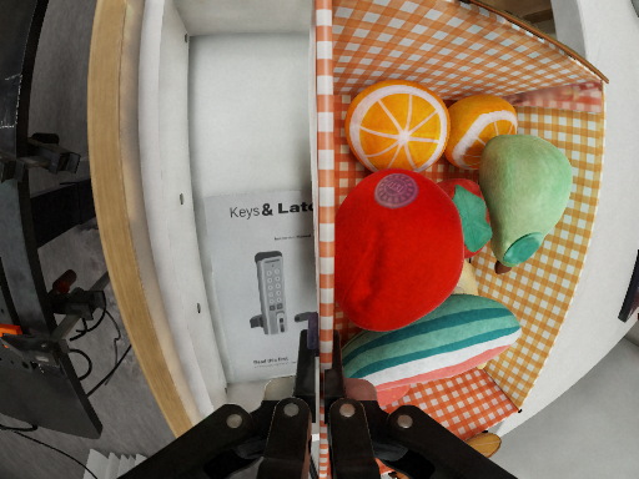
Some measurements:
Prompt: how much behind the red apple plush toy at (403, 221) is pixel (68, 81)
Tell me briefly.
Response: Something like 53.4 centimetres.

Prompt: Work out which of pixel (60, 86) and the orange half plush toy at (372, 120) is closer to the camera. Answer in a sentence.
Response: The orange half plush toy at (372, 120) is the nearer one.

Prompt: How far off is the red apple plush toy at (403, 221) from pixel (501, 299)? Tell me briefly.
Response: About 15.5 centimetres.

